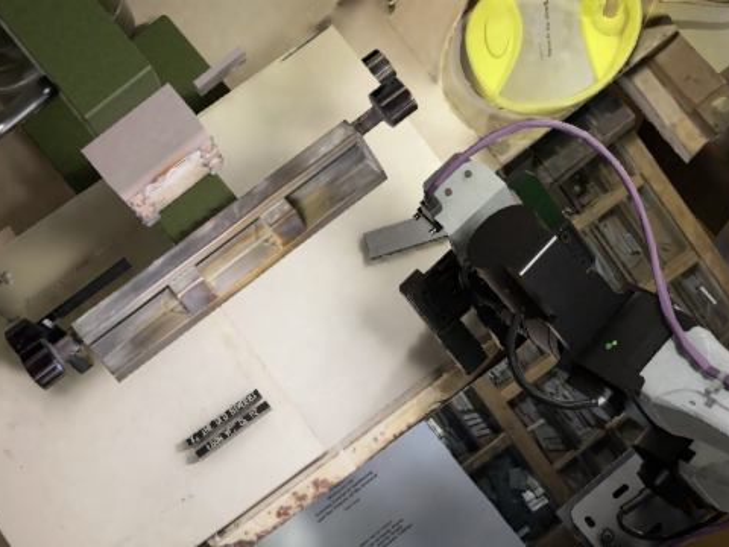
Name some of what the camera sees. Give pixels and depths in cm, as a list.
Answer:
- long metal fixture (255,239): 116.1 cm

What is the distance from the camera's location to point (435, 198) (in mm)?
1092

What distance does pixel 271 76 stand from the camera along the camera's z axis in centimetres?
131.3

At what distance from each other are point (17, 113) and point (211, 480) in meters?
0.365

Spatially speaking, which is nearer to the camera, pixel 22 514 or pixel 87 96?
pixel 87 96

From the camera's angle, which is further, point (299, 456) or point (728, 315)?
point (728, 315)

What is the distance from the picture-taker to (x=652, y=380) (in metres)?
0.977

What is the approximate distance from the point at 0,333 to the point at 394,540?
0.499m

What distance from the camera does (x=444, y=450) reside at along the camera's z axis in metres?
1.583

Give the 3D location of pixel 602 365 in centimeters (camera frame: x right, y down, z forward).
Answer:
(15.7, 6.1, 100.6)

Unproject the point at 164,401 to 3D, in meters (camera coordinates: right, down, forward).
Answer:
(-0.164, 0.106, 1.262)

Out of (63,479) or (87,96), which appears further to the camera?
(63,479)

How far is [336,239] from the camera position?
4.213 feet

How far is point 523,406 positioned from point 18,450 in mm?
577

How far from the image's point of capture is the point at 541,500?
1613 millimetres

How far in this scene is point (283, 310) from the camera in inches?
50.13

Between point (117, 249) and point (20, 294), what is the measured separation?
88 mm

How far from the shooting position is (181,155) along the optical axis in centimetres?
110.0
